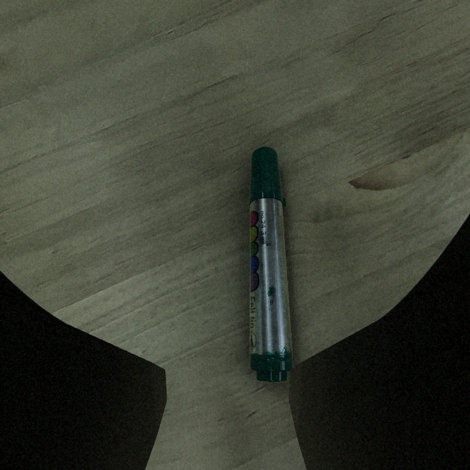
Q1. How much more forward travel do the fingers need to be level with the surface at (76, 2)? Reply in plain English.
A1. To be level with the surface at (76, 2), the gripper must still advance 19.0cm.

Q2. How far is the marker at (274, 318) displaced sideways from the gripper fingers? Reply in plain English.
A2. The left-right offset of the marker at (274, 318) with respect to the end effector is 2.0cm to the right.

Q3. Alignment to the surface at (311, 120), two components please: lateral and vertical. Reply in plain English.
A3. Before approaching the surface at (311, 120), the arm must first move 5.0cm to the right and 9.4cm up.

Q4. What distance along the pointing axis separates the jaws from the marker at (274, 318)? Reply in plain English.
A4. For the fingertips to be even with the marker at (274, 318), the arm must advance 4.1cm.

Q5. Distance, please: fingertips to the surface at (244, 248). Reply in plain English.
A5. The separation between the fingertips and the surface at (244, 248) measures 8.2cm.

